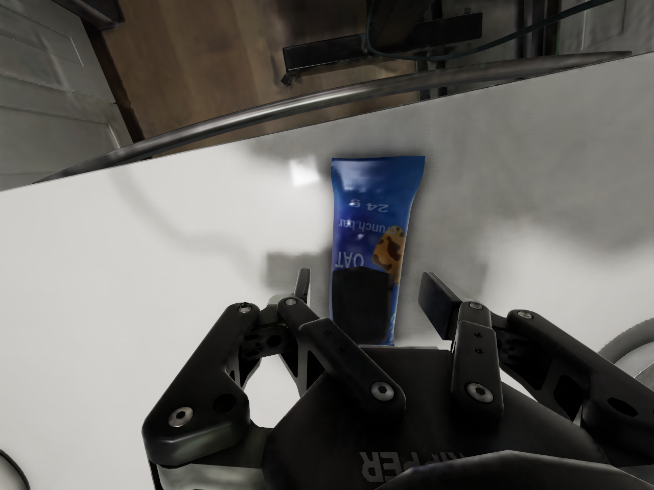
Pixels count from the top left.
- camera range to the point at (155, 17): 88 cm.
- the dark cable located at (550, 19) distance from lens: 37 cm.
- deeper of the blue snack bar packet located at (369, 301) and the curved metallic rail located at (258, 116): The curved metallic rail.
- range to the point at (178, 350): 20 cm.
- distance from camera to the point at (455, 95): 15 cm.
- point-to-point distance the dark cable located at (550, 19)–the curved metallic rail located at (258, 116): 44 cm.
